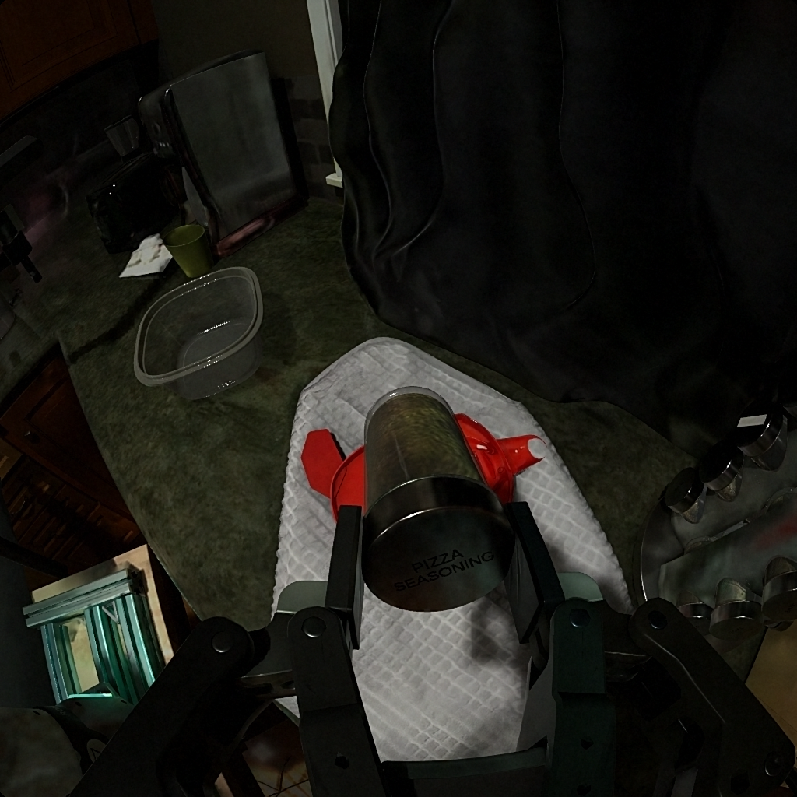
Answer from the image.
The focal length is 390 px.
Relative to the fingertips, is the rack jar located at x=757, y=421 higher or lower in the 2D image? Higher.
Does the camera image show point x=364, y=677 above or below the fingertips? Below.
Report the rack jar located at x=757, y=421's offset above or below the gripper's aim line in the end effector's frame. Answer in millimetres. Down 13 millimetres.
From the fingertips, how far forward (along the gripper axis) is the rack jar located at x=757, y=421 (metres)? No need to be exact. Approx. 0.08 metres.
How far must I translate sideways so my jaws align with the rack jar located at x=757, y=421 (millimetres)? Right 243 millimetres.
